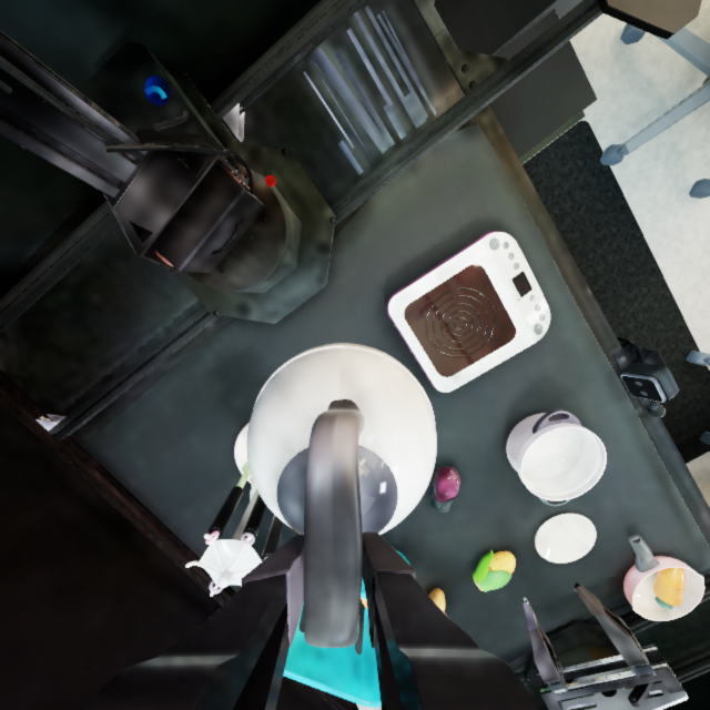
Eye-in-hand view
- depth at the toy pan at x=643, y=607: 528 mm
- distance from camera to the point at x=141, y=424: 469 mm
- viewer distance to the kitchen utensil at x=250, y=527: 293 mm
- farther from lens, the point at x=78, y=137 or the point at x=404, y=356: the point at x=404, y=356
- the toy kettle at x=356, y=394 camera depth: 155 mm
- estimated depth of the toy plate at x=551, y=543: 512 mm
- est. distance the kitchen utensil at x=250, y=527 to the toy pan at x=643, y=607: 699 mm
